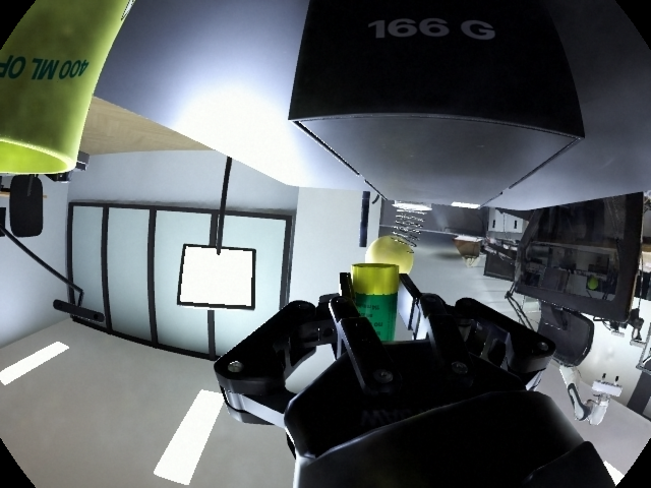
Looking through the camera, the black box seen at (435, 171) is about thirteen centimetres away.
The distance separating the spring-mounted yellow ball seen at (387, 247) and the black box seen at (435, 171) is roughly twenty-four centimetres.
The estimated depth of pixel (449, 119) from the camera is seven centimetres.
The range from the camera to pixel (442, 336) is nine centimetres.
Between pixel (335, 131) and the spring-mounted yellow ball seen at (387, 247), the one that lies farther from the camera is the spring-mounted yellow ball seen at (387, 247).
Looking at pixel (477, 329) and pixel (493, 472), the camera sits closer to pixel (493, 472).
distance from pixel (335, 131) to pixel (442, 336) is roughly nine centimetres
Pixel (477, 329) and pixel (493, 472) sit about eleven centimetres from each other.
